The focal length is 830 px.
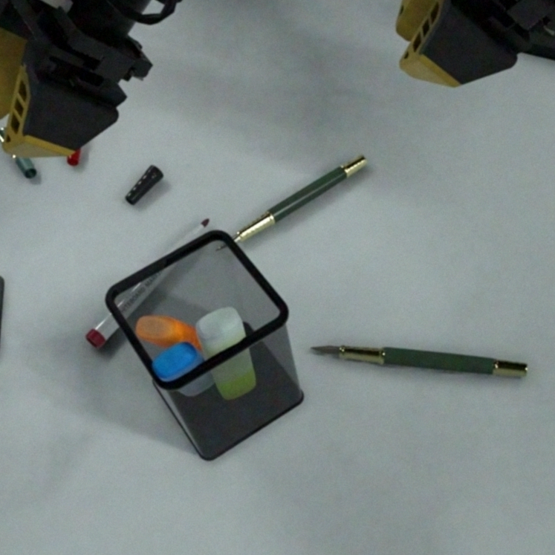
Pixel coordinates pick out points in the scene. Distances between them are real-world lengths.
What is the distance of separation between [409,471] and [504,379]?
88mm

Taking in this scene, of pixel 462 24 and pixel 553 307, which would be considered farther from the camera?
pixel 553 307

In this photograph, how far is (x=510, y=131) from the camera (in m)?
0.65

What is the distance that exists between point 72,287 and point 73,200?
0.09 m

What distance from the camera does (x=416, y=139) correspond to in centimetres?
66.3

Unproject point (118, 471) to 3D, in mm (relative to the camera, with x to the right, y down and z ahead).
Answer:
(-101, 123, 522)

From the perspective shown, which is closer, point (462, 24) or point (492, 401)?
point (462, 24)

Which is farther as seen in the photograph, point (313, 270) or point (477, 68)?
point (313, 270)

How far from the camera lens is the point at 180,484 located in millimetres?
511

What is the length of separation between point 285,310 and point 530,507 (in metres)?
0.18

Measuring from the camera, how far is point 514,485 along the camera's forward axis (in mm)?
483

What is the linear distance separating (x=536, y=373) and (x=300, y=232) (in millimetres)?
199

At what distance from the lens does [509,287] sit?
0.57m

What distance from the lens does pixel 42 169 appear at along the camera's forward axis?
27.55 inches

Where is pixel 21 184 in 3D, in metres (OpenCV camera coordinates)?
(-0.213, -0.077, 0.692)

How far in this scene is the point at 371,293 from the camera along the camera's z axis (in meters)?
0.58

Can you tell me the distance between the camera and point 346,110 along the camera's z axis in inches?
27.32
